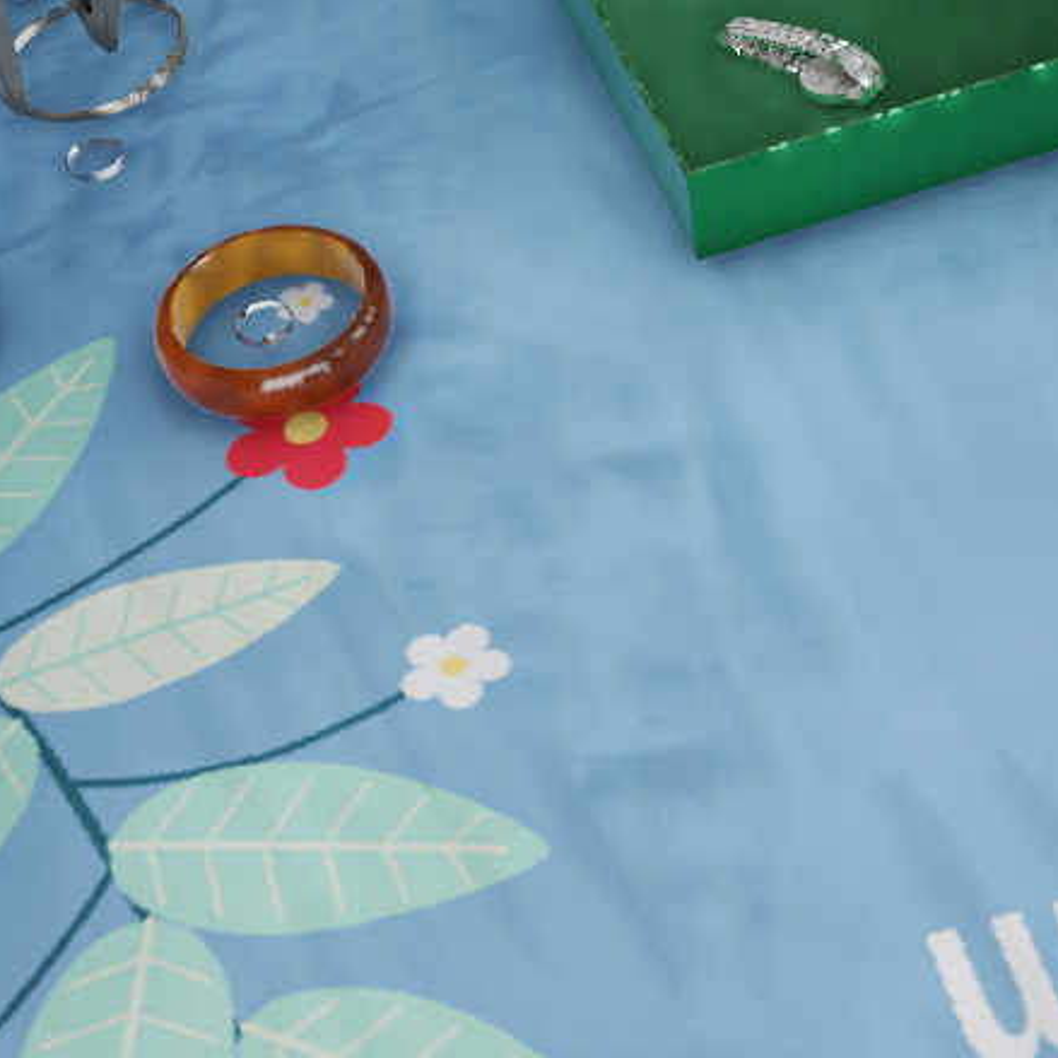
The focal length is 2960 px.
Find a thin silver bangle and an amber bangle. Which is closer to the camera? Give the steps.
Thin silver bangle: at (116, 107), depth ≈ 101.4 cm
Amber bangle: at (196, 377), depth ≈ 88.4 cm
Depths: 88.4 < 101.4
Closer: amber bangle
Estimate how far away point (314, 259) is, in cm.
92.7
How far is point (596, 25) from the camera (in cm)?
95.6
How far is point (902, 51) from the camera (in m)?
0.958
